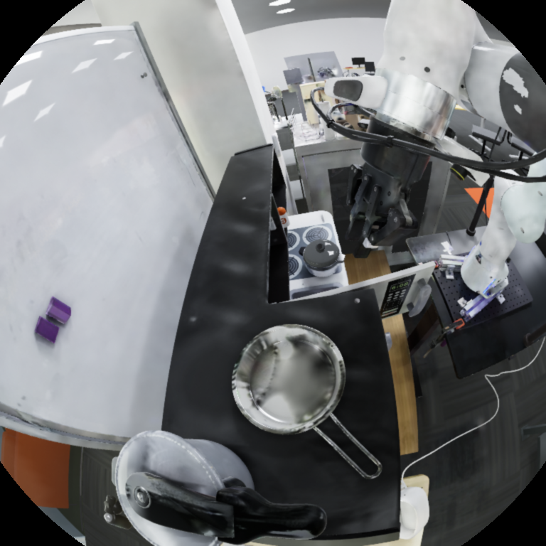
**Question:** Tell me how far into the scene the purple block located at (x=50, y=329) sits, measured from the camera.
1: 93 centimeters 2: 27 centimeters 3: 50 centimeters 4: 15 centimeters
**Answer:** 2: 27 centimeters

**Question:** what depth is the dark grey pot lid located at (x=321, y=258) at
1: 71 centimeters 2: 34 centimeters
**Answer:** 1: 71 centimeters

**Question:** Tell which is farther away: the point at (x=195, y=475) or the silver frying pan located at (x=311, y=379).
1: the point at (x=195, y=475) 2: the silver frying pan located at (x=311, y=379)
**Answer:** 2: the silver frying pan located at (x=311, y=379)

**Question:** Which is farther out, the point at (x=426, y=242) or the point at (x=315, y=411)?
1: the point at (x=426, y=242) 2: the point at (x=315, y=411)
**Answer:** 1: the point at (x=426, y=242)

